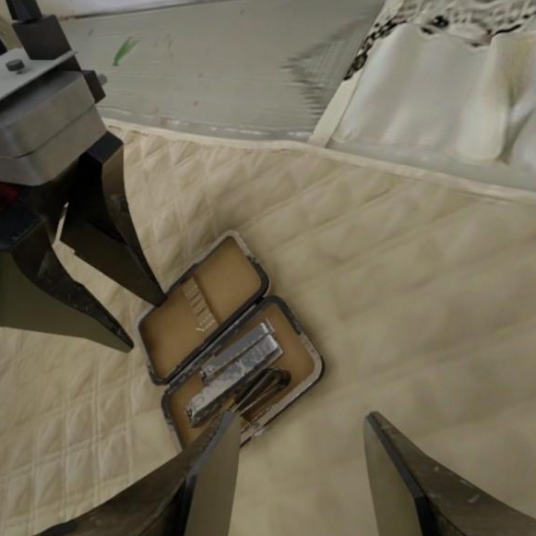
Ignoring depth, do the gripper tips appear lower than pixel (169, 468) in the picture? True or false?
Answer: False.
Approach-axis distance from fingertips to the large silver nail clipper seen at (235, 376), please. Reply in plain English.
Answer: To be level with the large silver nail clipper seen at (235, 376), the gripper must still advance 0.07 metres.
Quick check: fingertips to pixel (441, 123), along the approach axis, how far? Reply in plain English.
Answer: The axial distance from the jaws to pixel (441, 123) is 0.17 metres.
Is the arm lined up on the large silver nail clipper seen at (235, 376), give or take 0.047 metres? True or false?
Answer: false
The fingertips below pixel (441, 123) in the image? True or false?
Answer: True.
